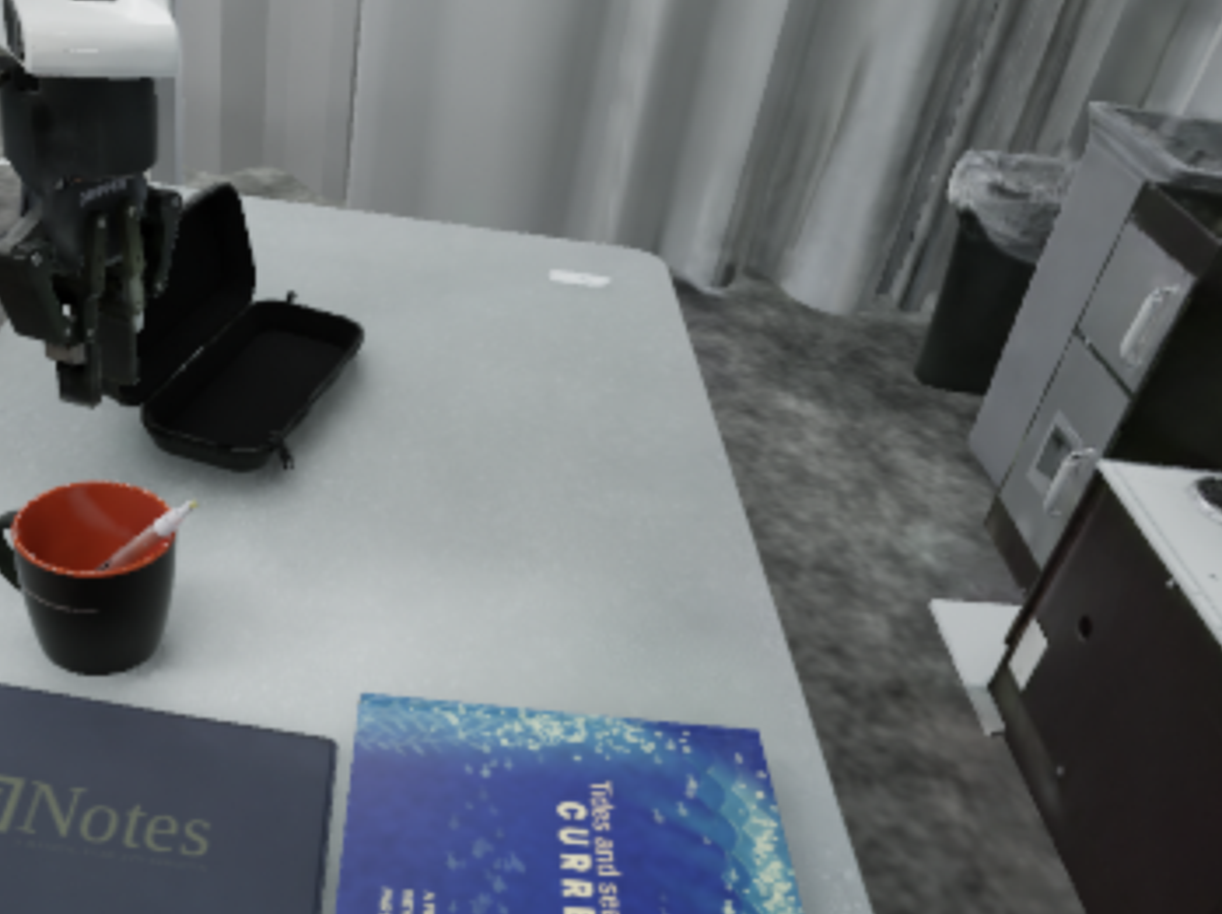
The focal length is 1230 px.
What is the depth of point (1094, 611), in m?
1.769
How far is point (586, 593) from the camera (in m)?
0.868
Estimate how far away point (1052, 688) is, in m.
1.853
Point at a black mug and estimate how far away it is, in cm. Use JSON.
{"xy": [106, 635], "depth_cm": 70.2}
